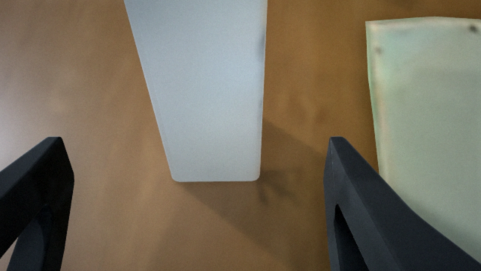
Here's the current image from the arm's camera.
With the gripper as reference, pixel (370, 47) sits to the right.
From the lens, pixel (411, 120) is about 16 centimetres away.
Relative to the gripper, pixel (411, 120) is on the right.
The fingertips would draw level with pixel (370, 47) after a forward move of 7 centimetres.
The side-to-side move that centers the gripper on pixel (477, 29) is 10 centimetres to the right.
